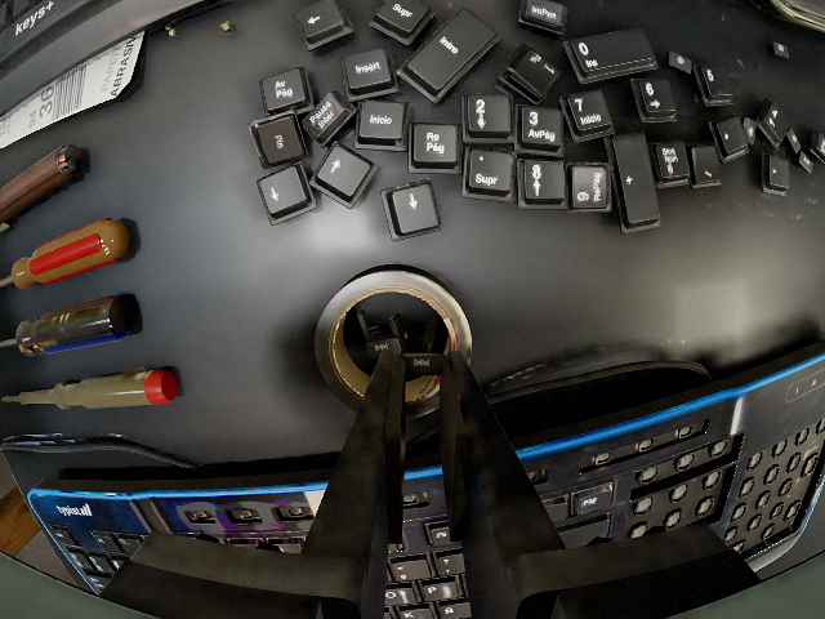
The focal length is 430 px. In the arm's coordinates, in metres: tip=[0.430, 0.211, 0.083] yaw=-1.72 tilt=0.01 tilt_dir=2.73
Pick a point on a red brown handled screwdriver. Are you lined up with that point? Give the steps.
Red brown handled screwdriver: at (71, 254)
Where the gripper would land: (420, 366)
Gap right in the picture ≈ -0.138 m
Gap up in the picture ≈ 0.048 m
Picture right, in the arm's axes = (cos(yaw), sin(yaw)) = (cos(-1.72), sin(-1.72)) = (-0.149, -0.989)
Picture up, in the arm's axes = (-sin(yaw), cos(yaw)) = (0.989, -0.149)
Move = gap right × picture right + gap up × picture up = -0.138 × (-0.149, -0.989) + 0.048 × (0.989, -0.149) = (0.068, 0.129) m
Target = tip + move = (0.430, 0.211) + (0.068, 0.129) = (0.498, 0.340) m
Length of the move = √(0.068² + 0.129²) = 0.146 m
Lined up (within 0.02 m)? 0.146 ≥ 0.02, so no
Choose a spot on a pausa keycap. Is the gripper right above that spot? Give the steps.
Pausa keycap: at (322, 132)
Where the gripper would land: (420, 366)
Gap right in the picture ≈ -0.032 m
Gap up in the picture ≈ 0.083 m
Picture right, in the arm's axes = (cos(yaw), sin(yaw)) = (cos(-1.72), sin(-1.72)) = (-0.149, -0.989)
Picture up, in the arm's axes = (-sin(yaw), cos(yaw)) = (0.989, -0.149)
Move = gap right × picture right + gap up × picture up = -0.032 × (-0.149, -0.989) + 0.083 × (0.989, -0.149) = (0.087, 0.019) m
Target = tip + move = (0.430, 0.211) + (0.087, 0.019) = (0.517, 0.230) m
Length of the move = √(0.087² + 0.019²) = 0.089 m
Lined up (within 0.02 m)? 0.089 ≥ 0.02, so no
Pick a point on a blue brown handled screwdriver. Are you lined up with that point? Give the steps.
Blue brown handled screwdriver: at (114, 316)
Where the gripper would land: (420, 366)
Gap right in the picture ≈ -0.119 m
Gap up in the picture ≈ 0.023 m
Picture right, in the arm's axes = (cos(yaw), sin(yaw)) = (cos(-1.72), sin(-1.72)) = (-0.149, -0.989)
Picture up, in the arm's axes = (-sin(yaw), cos(yaw)) = (0.989, -0.149)
Move = gap right × picture right + gap up × picture up = -0.119 × (-0.149, -0.989) + 0.023 × (0.989, -0.149) = (0.040, 0.114) m
Target = tip + move = (0.430, 0.211) + (0.040, 0.114) = (0.470, 0.325) m
Length of the move = √(0.040² + 0.114²) = 0.121 m
Lined up (within 0.02 m)? 0.121 ≥ 0.02, so no
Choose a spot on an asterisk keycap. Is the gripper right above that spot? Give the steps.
Asterisk keycap: at (727, 141)
Where the gripper would land: (420, 366)
Gap right in the picture ≈ 0.124 m
Gap up in the picture ≈ 0.091 m
Picture right, in the arm's axes = (cos(yaw), sin(yaw)) = (cos(-1.72), sin(-1.72)) = (-0.149, -0.989)
Picture up, in the arm's axes = (-sin(yaw), cos(yaw)) = (0.989, -0.149)
Move = gap right × picture right + gap up × picture up = 0.124 × (-0.149, -0.989) + 0.091 × (0.989, -0.149) = (0.072, -0.136) m
Target = tip + move = (0.430, 0.211) + (0.072, -0.136) = (0.502, 0.075) m
Length of the move = √(0.072² + (-0.136)²) = 0.154 m
Lined up (within 0.02 m)? 0.154 ≥ 0.02, so no
